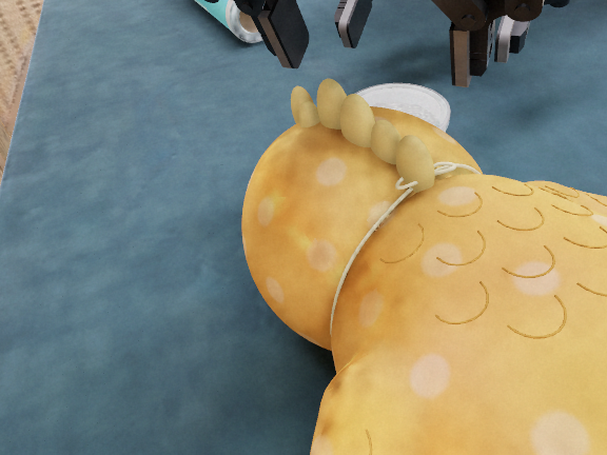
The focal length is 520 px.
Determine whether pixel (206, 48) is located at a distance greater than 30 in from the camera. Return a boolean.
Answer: false
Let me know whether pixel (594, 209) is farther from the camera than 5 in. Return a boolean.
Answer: true
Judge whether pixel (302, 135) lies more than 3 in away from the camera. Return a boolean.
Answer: true
